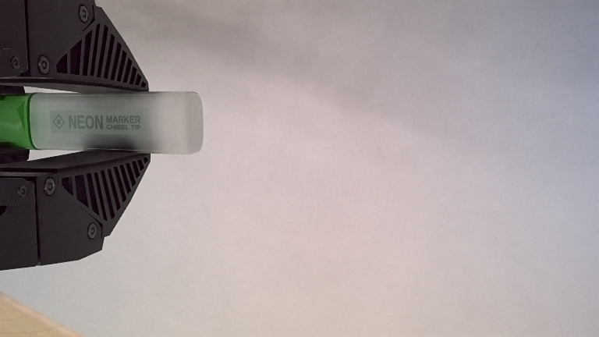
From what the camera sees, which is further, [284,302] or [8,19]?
[284,302]

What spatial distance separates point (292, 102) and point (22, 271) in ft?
0.958

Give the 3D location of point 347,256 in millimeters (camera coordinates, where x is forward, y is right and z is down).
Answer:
(349, 33, 60)

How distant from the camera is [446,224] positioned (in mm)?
326

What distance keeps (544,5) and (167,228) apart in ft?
0.985

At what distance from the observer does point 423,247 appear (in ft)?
1.088

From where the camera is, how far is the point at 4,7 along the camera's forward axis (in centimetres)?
11.9

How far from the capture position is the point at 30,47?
12.9 cm

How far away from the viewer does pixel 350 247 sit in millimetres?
348

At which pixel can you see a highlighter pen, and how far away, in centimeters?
[124,112], 19.1 centimeters

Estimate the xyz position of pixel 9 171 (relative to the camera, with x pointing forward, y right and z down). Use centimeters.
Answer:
(14.3, -8.2, 0.1)

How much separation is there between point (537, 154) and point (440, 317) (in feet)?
0.398

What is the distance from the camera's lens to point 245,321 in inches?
14.97

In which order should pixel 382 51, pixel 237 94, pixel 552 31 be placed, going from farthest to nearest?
pixel 237 94
pixel 382 51
pixel 552 31

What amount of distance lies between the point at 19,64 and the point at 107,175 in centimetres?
5.5

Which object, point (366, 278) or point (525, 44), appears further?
point (366, 278)

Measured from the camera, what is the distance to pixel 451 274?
1.075 ft

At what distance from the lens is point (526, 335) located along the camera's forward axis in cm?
31.7
